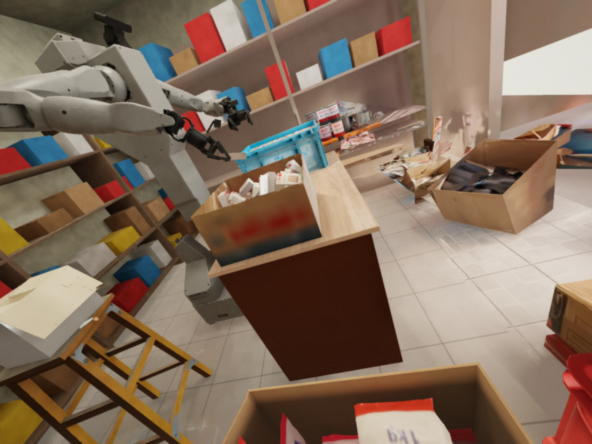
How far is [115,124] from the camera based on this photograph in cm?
70.8

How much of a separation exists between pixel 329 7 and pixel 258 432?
2.636 metres

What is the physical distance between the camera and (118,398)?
0.863 metres

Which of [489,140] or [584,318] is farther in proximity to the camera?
[489,140]

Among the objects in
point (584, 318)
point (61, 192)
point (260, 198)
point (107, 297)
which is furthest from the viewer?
point (61, 192)

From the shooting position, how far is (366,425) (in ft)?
1.077

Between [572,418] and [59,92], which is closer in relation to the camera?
[572,418]

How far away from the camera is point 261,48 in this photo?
2248 mm

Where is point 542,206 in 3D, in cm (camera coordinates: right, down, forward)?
(157.3, -10.1, 145.8)

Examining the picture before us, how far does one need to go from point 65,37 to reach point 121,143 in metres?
0.469

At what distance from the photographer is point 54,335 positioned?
78.2cm

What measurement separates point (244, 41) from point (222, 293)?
6.937ft

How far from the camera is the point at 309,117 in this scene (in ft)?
7.432

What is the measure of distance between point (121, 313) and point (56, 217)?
1395 millimetres

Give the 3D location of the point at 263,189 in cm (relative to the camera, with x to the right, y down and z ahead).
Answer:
(-10.1, -10.1, 71.8)

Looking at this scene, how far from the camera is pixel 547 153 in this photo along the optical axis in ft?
4.353

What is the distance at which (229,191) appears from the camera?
1092 mm
